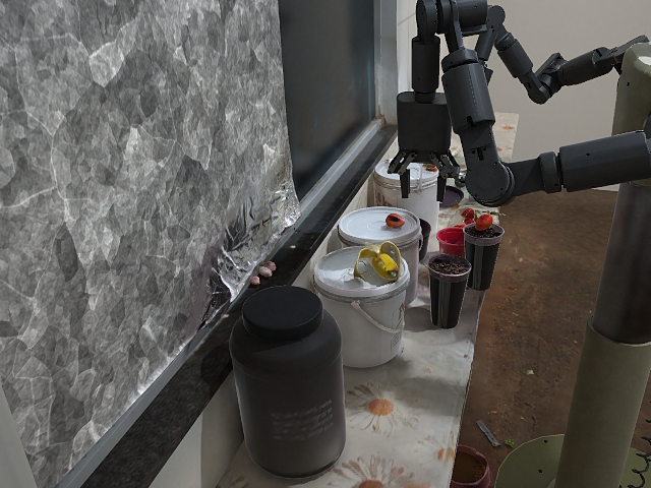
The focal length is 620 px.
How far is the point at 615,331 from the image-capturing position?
1416mm

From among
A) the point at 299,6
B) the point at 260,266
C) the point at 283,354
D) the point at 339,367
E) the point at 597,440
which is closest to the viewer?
the point at 283,354

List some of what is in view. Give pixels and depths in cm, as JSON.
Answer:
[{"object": "black cup", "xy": [451, 291], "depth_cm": 127.5}, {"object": "large black jar", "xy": [286, 432], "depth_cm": 92.3}]

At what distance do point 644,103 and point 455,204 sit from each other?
78.9 centimetres

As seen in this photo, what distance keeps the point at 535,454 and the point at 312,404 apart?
1.27 m

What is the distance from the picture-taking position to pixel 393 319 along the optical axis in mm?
1193

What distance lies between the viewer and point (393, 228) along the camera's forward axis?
137.5 centimetres

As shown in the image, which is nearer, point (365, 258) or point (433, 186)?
point (365, 258)

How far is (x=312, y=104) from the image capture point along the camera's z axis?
4.759 ft

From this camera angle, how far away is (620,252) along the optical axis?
1346mm

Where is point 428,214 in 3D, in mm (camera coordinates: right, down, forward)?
(280, -81, 1684)

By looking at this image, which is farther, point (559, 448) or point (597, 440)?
point (559, 448)

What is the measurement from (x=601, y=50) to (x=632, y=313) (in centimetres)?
72.0

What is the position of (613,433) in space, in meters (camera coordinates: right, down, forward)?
(0.707, 0.465, 1.524)

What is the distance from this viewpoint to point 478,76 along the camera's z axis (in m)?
0.95

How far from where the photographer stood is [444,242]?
151.8 cm

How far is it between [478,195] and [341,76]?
79.6 centimetres

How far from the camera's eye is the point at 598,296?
4.745 ft
